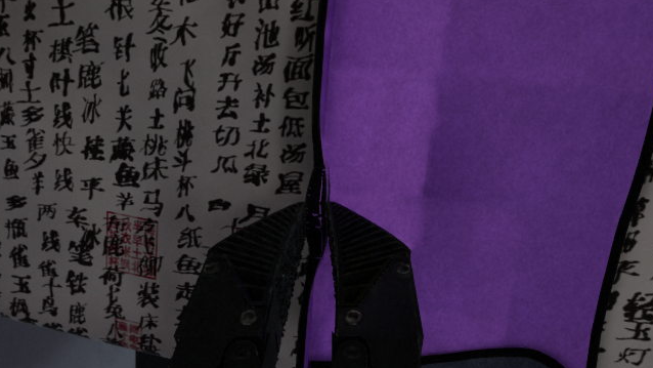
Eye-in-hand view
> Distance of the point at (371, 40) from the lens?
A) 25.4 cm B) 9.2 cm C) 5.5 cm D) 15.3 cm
A
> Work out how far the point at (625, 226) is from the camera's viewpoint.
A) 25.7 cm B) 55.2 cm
A
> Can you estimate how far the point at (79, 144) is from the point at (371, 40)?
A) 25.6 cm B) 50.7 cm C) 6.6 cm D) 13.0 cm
A
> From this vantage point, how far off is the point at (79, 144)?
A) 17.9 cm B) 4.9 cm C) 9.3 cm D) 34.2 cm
D
